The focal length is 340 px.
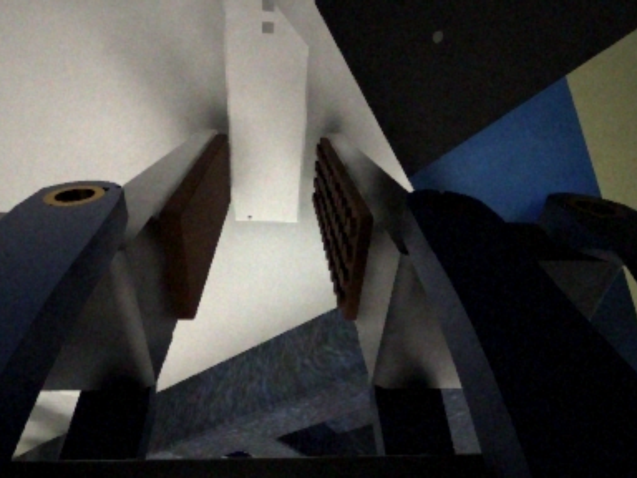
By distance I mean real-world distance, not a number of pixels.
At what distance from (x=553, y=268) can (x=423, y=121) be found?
0.479 m

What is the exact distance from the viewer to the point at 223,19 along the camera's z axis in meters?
0.079

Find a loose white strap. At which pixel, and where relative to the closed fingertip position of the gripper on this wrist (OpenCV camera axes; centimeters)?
[282, 62], offset (0.5, -2.5, -1.3)

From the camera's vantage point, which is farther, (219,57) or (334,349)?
(334,349)

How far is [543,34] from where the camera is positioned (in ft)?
1.410

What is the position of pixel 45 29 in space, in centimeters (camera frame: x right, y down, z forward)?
(-6.7, -5.1, 7.8)

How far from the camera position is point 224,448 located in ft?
0.479

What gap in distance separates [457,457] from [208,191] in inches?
2.32

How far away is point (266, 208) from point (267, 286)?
0.131ft

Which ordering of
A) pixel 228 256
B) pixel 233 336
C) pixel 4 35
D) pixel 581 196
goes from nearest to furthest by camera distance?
pixel 581 196 → pixel 4 35 → pixel 228 256 → pixel 233 336

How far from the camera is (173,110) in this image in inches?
3.64

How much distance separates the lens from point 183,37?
0.268ft

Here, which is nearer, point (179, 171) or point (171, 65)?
point (179, 171)

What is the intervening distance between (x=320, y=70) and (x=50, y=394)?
0.670 feet

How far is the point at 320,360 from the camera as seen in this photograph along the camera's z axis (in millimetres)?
131

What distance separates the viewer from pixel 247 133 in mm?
94

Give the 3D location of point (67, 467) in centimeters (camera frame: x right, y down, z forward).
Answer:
(-1.3, 1.2, 1.7)

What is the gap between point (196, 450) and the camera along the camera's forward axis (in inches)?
5.74
